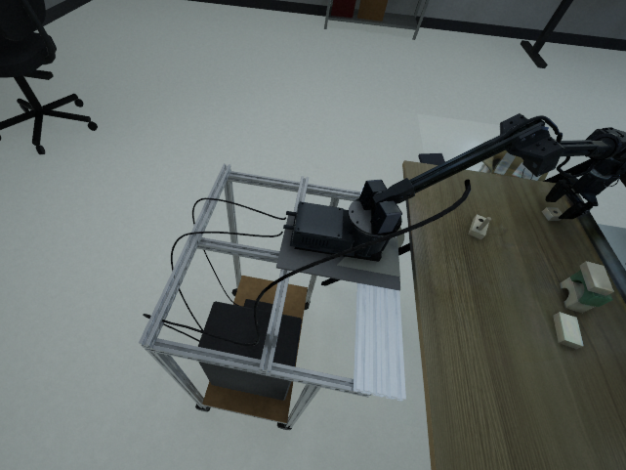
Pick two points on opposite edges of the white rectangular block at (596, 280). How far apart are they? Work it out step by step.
True size ~ 6.3 cm
Opposite edges: (589, 261), (602, 294)
Apparent size = sqrt((602 - 589)**2 + (294 - 261)**2) = 35 px
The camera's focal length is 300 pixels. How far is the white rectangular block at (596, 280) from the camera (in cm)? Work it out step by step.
Depth = focal length * true size / apparent size = 300 * 6.3 / 35 = 54.0 cm
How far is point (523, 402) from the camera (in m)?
0.468
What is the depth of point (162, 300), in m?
0.554
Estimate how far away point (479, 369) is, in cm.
49.4
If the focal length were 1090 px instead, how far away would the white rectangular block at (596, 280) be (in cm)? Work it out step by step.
Depth = focal length * true size / apparent size = 1090 * 6.3 / 35 = 196.2 cm
